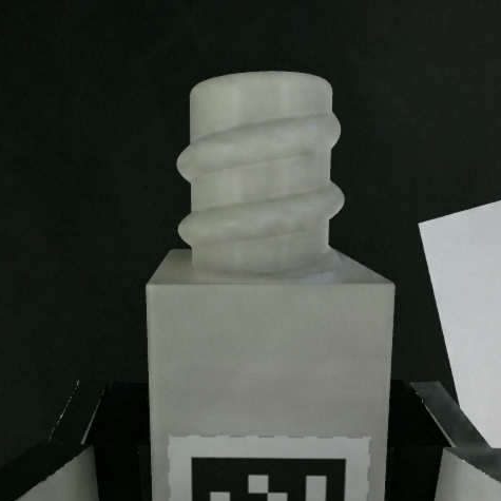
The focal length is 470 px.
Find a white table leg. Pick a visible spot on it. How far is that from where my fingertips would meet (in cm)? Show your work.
Where the fingertips would meet: pixel (254, 415), depth ≈ 8.2 cm
White table leg: pixel (295, 419), depth ≈ 5.8 cm
Ahead = object depth − fingertip depth = 5.8 − 8.2 = -2.4 cm
Right of the fingertips ≈ 0.2 cm
Down from the fingertips ≈ -0.8 cm
Straight-line distance = √(ahead² + right² + down²) = √((-2.4)² + 0.2² + (-0.8)²) = 2.5 cm
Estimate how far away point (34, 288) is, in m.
0.146
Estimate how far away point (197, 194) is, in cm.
6.5
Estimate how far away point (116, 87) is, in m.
0.136
